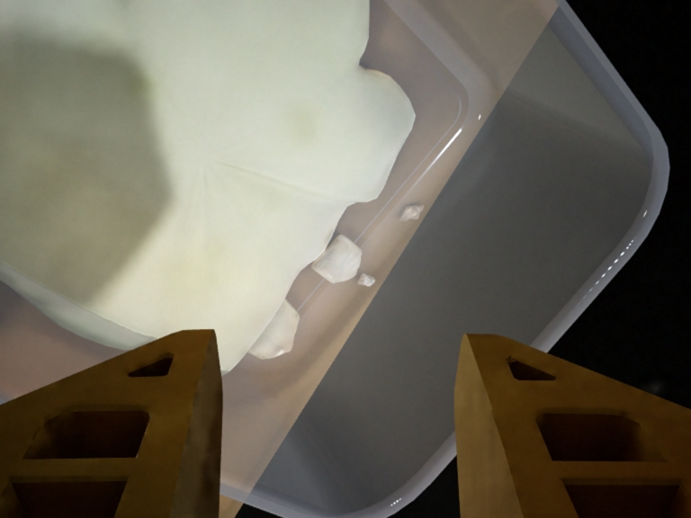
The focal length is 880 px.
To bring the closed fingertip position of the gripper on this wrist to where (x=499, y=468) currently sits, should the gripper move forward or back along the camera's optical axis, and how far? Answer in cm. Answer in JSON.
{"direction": "back", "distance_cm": 3.1}

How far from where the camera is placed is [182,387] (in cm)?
9.4

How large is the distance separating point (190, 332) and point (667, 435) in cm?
5.5

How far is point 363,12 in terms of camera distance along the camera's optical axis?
206 millimetres

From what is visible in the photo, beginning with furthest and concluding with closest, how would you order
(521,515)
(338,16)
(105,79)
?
(338,16), (105,79), (521,515)

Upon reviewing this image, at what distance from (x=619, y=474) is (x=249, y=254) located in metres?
0.149

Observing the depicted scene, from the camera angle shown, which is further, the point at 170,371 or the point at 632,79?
the point at 632,79

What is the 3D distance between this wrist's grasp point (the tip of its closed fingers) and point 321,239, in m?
0.119

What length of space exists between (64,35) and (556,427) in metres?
0.128

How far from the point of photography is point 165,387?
94mm

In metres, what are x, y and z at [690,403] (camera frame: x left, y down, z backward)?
(-0.080, 0.034, -0.206)

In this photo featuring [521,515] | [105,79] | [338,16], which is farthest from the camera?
[338,16]

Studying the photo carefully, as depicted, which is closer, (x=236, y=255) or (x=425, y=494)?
(x=236, y=255)

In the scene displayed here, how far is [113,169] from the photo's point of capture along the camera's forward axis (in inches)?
7.51

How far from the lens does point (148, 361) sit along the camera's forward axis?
0.329 ft

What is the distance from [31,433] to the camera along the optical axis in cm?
8.5

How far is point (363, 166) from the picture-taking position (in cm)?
22.6

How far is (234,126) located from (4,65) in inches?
2.01

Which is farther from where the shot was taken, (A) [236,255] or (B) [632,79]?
(B) [632,79]

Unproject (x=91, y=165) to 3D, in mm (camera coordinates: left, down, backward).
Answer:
(55, -20, -189)

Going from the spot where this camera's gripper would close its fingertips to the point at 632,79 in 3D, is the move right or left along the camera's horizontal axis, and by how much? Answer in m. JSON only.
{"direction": "right", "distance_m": 0.080}

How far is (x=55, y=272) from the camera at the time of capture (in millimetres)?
195

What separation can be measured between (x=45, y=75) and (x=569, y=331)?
0.476 ft

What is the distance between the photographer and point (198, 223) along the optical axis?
207 millimetres

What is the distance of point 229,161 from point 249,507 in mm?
148

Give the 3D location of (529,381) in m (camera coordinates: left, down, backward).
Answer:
(-0.020, 0.014, -0.097)

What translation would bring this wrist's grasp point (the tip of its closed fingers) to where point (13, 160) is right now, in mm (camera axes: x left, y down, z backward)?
(68, -35, -65)
